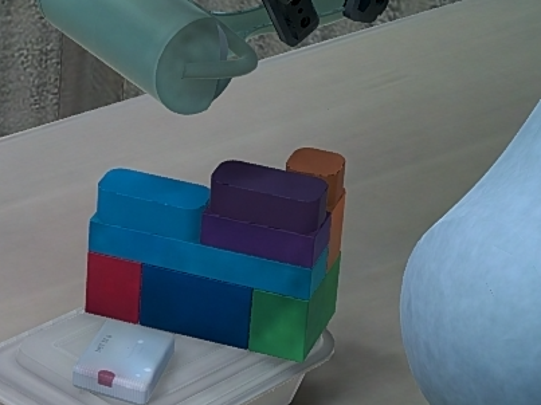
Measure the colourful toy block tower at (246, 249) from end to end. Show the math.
Real size ≈ 13.7 cm
Edges: (88, 237), (340, 257)
Apparent size = √((340 - 88)² + (257 - 237)²) = 253 px
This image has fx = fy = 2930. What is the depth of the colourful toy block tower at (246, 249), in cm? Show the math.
Depth = focal length · real size / apparent size = 2930 · 13.7 / 253 = 158.7 cm
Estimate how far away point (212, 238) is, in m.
1.56
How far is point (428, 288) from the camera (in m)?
1.03
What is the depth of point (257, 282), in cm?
156.0
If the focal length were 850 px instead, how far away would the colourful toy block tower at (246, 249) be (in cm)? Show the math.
Depth = focal length · real size / apparent size = 850 · 13.7 / 253 = 46.0 cm
